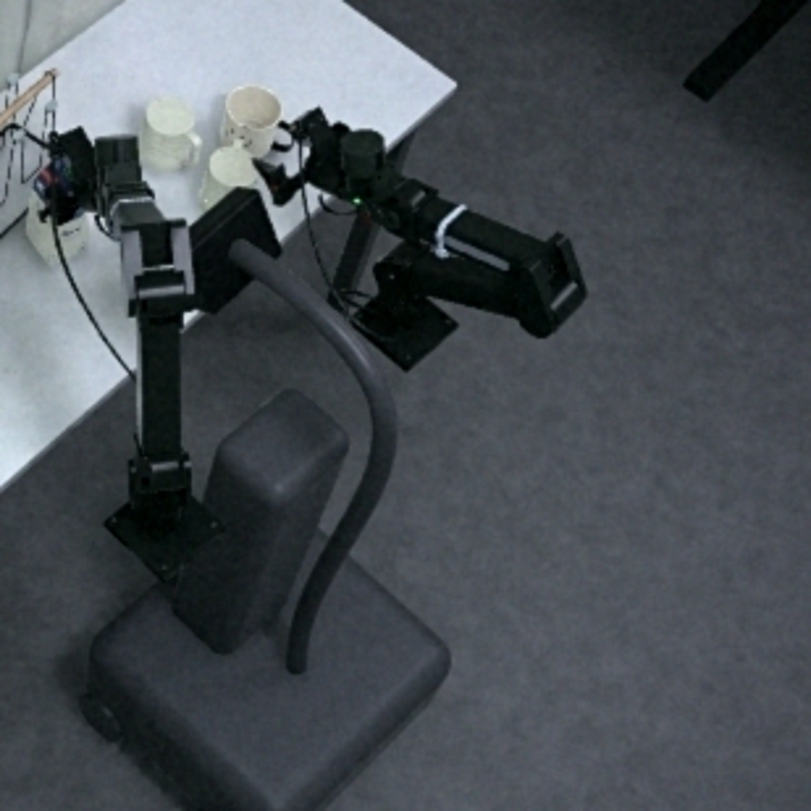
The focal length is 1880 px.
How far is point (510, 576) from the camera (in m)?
3.558
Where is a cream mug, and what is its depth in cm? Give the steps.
Pixel: (177, 129)
Edge pixels: (170, 97), (170, 173)
Span in the image = 173 - 97 = 76 px
Physical span ~ 12.3 cm
Depth = focal length * physical span / span in the image = 1880 * 12.3 / 76 = 304.3 cm
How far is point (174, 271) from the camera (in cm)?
235.7
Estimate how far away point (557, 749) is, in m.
3.375
